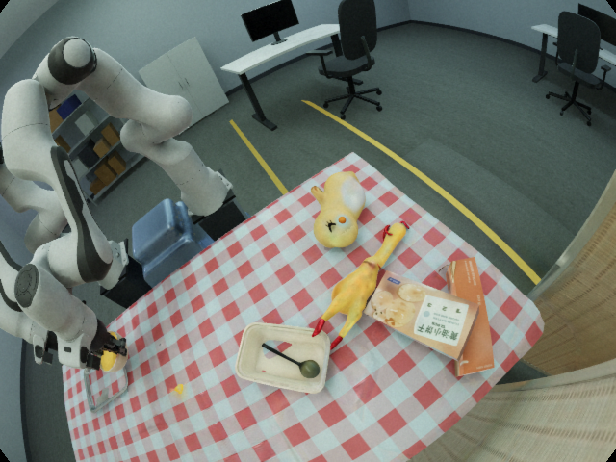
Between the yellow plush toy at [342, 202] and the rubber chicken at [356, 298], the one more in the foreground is the rubber chicken.
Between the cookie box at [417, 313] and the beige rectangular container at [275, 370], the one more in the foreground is the cookie box.
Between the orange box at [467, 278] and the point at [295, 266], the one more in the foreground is the orange box at [467, 278].
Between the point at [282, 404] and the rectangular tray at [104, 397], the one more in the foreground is the point at [282, 404].
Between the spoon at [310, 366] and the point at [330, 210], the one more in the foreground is the spoon at [310, 366].
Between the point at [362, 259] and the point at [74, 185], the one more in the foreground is the point at [74, 185].
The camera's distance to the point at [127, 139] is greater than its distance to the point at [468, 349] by 0.232 m.
